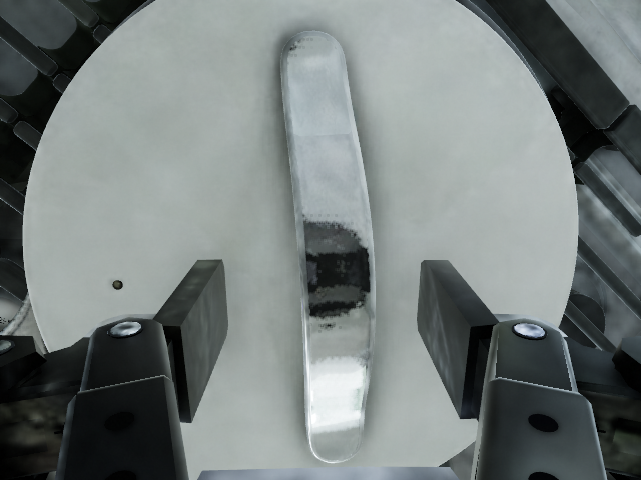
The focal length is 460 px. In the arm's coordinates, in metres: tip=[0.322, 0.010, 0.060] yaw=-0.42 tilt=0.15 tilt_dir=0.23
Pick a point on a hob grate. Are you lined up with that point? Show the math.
Hob grate: at (574, 75)
Where the gripper would land: (317, 281)
Error right in the picture ≈ 0.179 m
Error up in the picture ≈ 0.081 m
Picture right, in the arm's axes = (cos(yaw), sin(yaw)) = (cos(-0.42), sin(-0.42)) = (0.913, -0.408)
Picture up, in the arm's axes = (-sin(yaw), cos(yaw)) = (0.408, 0.913)
Move = error right × picture right + error up × picture up = 0.179 × (0.913, -0.408) + 0.081 × (0.408, 0.913) = (0.196, 0.001) m
Goal = tip + move = (0.322, 0.010) + (0.196, 0.001) = (0.518, 0.011) m
Length of the move = √(0.196² + 0.001²) = 0.196 m
Lined up (within 0.02 m)? 0.196 ≥ 0.02, so no
